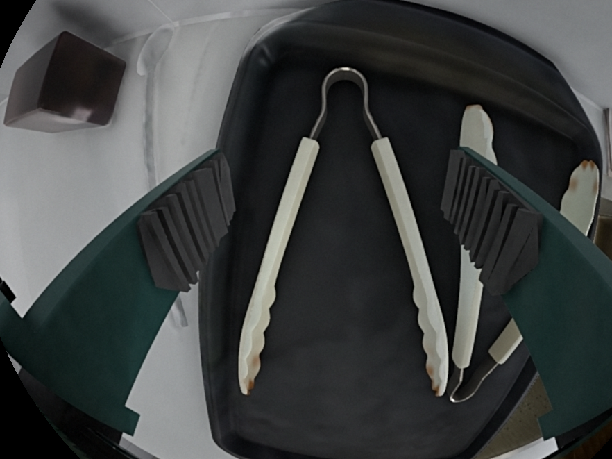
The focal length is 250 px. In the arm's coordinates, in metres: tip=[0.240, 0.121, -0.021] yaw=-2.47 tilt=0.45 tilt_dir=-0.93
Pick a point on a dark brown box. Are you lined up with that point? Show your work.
Dark brown box: pixel (94, 85)
Where the gripper would land: (338, 182)
Offset right in the picture ≈ -0.185 m
Offset up in the picture ≈ 0.082 m
Picture right, in the arm's axes = (cos(yaw), sin(yaw)) = (cos(-2.47), sin(-2.47)) = (-0.783, -0.622)
Picture up, in the arm's axes = (-sin(yaw), cos(yaw)) = (0.622, -0.783)
Move = offset right × picture right + offset up × picture up = -0.185 × (-0.783, -0.622) + 0.082 × (0.622, -0.783) = (0.196, 0.051) m
Goal = tip + move = (0.240, 0.121) + (0.196, 0.051) = (0.436, 0.172) m
Length of the move = √(0.196² + 0.051²) = 0.203 m
Lined up (within 0.02 m)? 0.203 ≥ 0.02, so no
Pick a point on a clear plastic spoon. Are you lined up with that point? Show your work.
Clear plastic spoon: pixel (146, 60)
Where the gripper would land: (338, 182)
Offset right in the picture ≈ -0.150 m
Offset up in the picture ≈ 0.102 m
Picture right, in the arm's axes = (cos(yaw), sin(yaw)) = (cos(-2.47), sin(-2.47)) = (-0.783, -0.622)
Picture up, in the arm's axes = (-sin(yaw), cos(yaw)) = (0.622, -0.783)
Move = offset right × picture right + offset up × picture up = -0.150 × (-0.783, -0.622) + 0.102 × (0.622, -0.783) = (0.181, 0.013) m
Goal = tip + move = (0.240, 0.121) + (0.181, 0.013) = (0.421, 0.134) m
Length of the move = √(0.181² + 0.013²) = 0.181 m
Lined up (within 0.02 m)? 0.181 ≥ 0.02, so no
